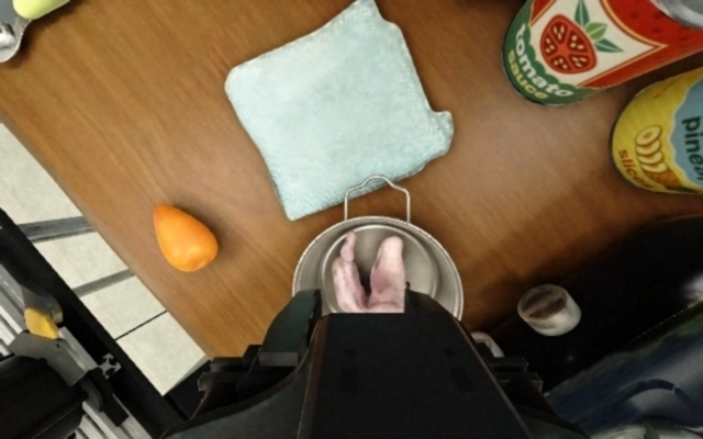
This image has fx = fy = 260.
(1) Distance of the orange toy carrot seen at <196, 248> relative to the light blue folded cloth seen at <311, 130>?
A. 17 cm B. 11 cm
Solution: B. 11 cm
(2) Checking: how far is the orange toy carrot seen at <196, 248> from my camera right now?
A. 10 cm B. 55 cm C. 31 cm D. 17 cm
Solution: D. 17 cm
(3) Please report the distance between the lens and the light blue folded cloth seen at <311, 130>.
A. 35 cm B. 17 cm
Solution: B. 17 cm
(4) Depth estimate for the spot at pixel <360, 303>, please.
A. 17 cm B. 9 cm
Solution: A. 17 cm
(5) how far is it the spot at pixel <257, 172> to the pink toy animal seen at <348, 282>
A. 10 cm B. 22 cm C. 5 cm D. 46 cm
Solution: A. 10 cm
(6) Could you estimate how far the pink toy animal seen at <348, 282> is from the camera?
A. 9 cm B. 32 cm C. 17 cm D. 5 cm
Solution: C. 17 cm
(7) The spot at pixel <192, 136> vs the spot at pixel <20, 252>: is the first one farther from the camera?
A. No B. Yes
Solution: A. No
